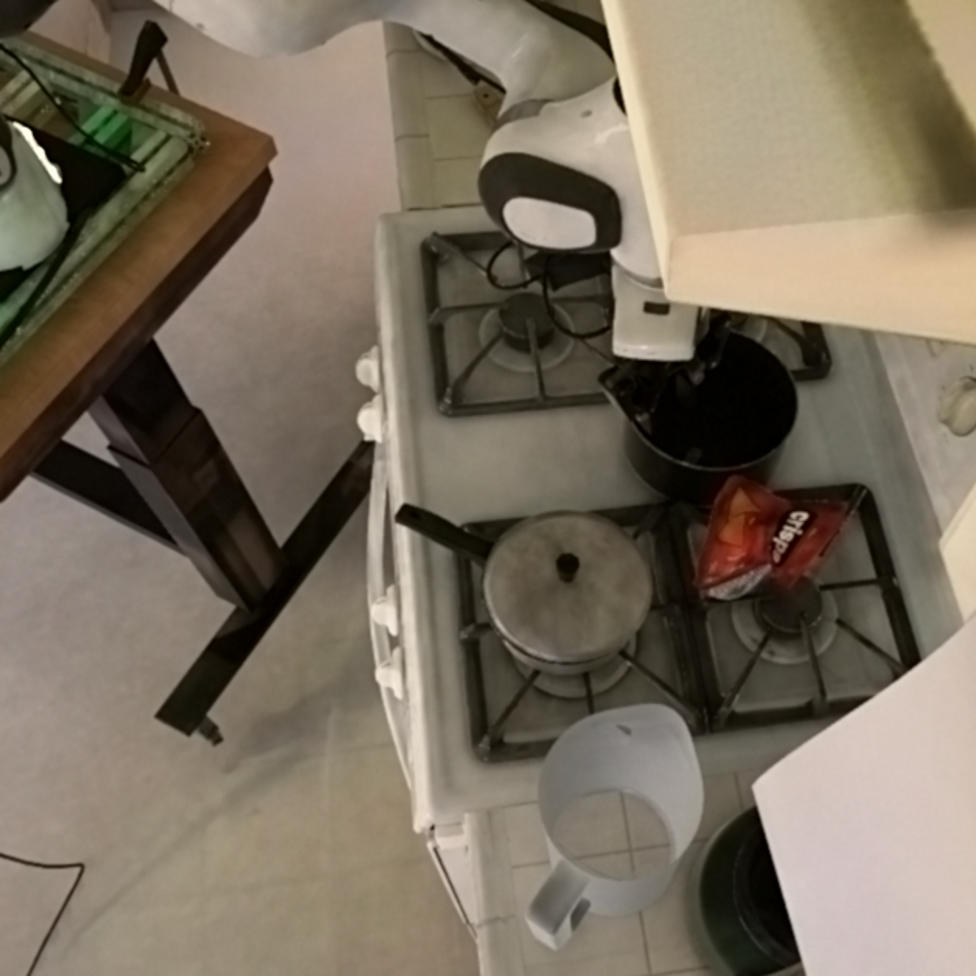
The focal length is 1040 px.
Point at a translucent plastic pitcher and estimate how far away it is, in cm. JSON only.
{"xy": [637, 766], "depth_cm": 91.7}
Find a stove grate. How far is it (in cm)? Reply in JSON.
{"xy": [678, 625], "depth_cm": 106.3}
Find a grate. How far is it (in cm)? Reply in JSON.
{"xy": [728, 718], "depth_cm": 102.2}
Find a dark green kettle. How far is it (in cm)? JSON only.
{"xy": [717, 944], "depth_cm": 86.3}
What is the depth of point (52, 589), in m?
2.06
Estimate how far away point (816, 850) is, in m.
0.71
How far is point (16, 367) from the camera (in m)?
1.13
